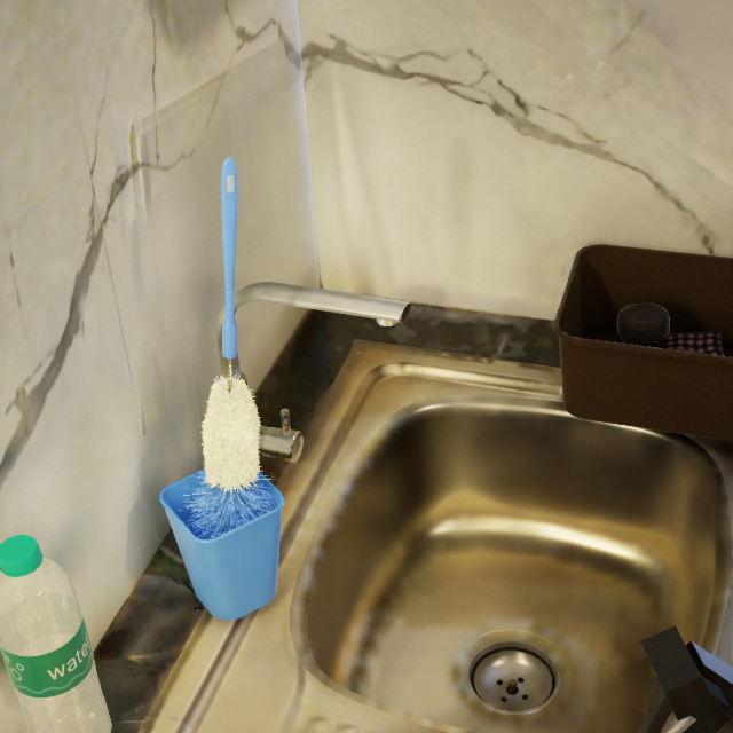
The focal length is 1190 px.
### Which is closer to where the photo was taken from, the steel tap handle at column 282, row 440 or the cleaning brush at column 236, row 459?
the cleaning brush

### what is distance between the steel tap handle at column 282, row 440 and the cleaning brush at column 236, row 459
approx. 163 millimeters

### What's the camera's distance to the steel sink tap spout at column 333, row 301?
approx. 968 millimeters

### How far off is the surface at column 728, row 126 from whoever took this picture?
approx. 1164 millimeters

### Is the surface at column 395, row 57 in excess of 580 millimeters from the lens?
yes

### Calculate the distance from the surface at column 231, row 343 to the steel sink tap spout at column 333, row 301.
approx. 111 millimeters

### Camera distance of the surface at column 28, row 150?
approx. 793 millimeters

